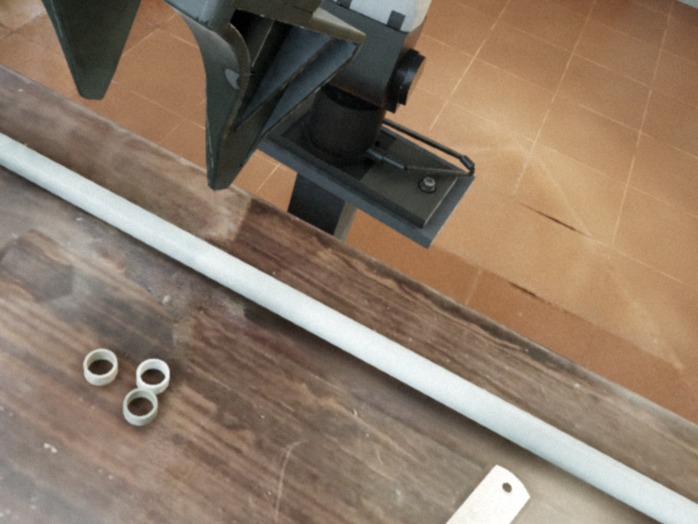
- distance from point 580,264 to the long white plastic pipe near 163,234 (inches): 53
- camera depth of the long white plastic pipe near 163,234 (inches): 20
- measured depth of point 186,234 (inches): 20
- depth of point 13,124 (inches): 22
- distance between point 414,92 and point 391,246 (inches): 23
